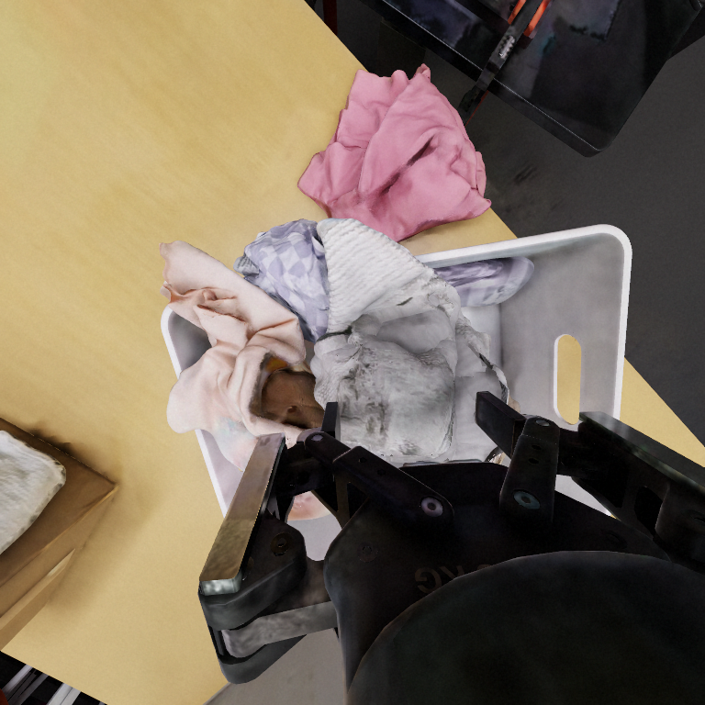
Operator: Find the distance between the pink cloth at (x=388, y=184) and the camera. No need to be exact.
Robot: 27 centimeters
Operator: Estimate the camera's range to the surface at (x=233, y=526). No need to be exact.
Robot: 7 centimeters
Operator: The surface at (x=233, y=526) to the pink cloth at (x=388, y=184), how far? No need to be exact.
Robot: 32 centimeters
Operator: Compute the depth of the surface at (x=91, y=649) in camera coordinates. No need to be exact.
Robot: 53 centimeters
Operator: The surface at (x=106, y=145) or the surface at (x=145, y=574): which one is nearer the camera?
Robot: The surface at (x=106, y=145)
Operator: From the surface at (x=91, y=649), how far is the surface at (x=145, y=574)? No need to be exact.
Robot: 26 centimeters
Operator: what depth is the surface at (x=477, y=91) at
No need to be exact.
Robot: 31 centimeters
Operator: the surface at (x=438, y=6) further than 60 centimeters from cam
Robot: No
